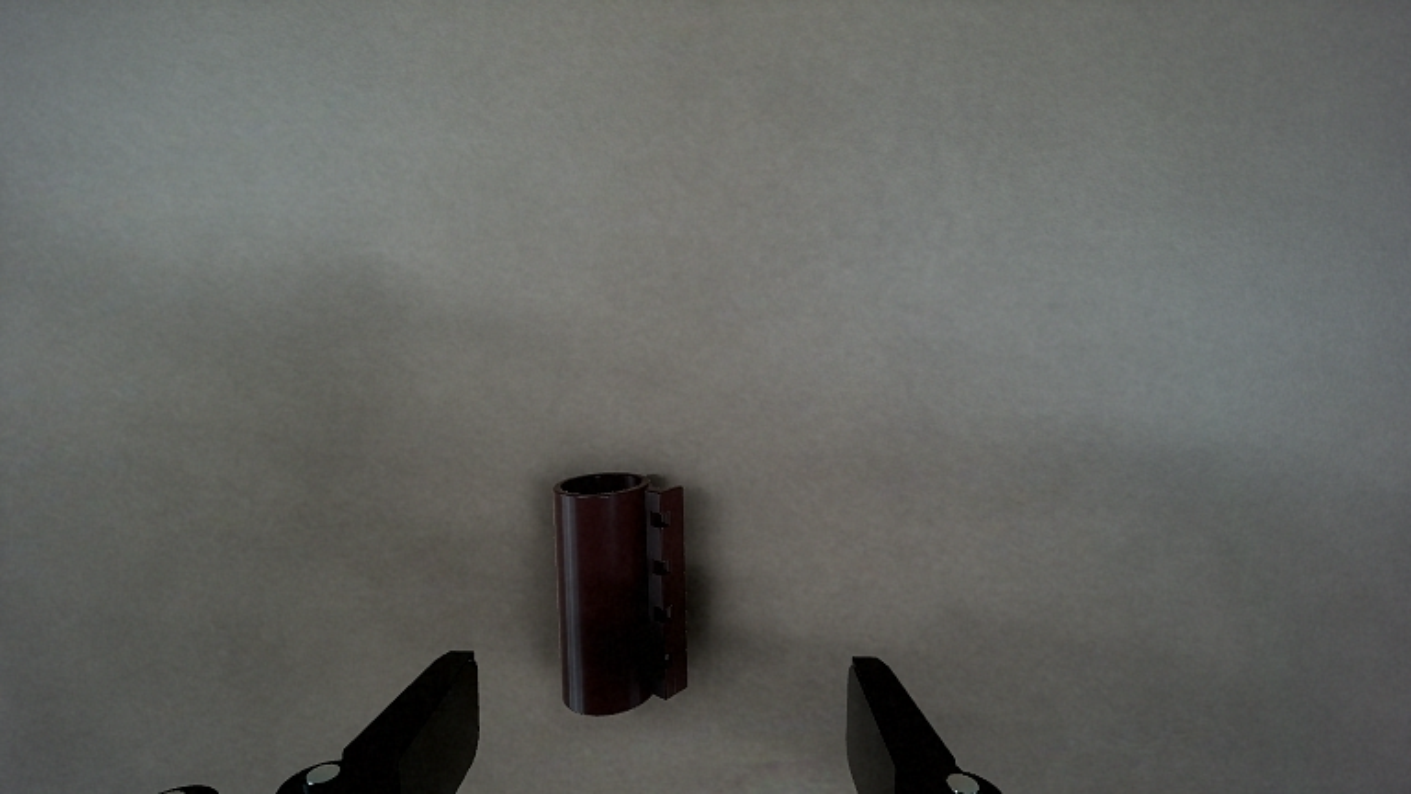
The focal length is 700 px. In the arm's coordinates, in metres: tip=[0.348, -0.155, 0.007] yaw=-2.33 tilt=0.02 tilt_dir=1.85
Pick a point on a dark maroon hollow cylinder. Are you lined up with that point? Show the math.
Dark maroon hollow cylinder: pixel (607, 620)
Spot straight below the gripper: (675, 611)
Offset right in the image ≈ -0.018 m
Offset up in the image ≈ 0.001 m
Image right, in the arm's axes = (cos(yaw), sin(yaw)) = (cos(-2.33), sin(-2.33)) = (-0.688, -0.725)
Image up, in the arm's axes = (-sin(yaw), cos(yaw)) = (0.725, -0.688)
Move = offset right * image right + offset up * image up = -0.018 * (-0.688, -0.725) + 0.001 * (0.725, -0.688) = (0.013, 0.012) m
New position = tip + move = (0.348, -0.155) + (0.013, 0.012) = (0.361, -0.143) m
Distance to move = sqrt(0.013^2 + 0.012^2) = 0.018 m
Lined up (within 0.02 m)? 0.018 < 0.02, so yes
